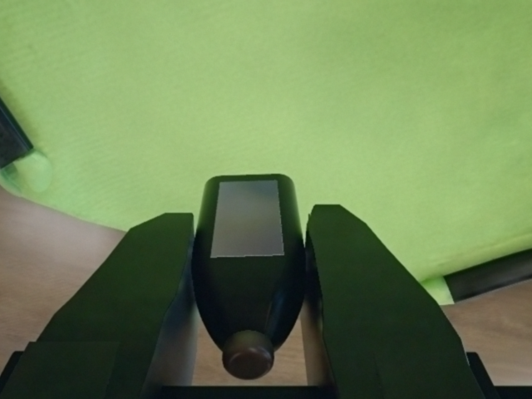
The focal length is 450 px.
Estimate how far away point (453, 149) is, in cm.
16.5
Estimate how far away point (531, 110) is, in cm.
15.7
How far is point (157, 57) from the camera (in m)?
0.148
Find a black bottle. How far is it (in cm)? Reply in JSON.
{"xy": [235, 276], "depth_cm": 7.6}
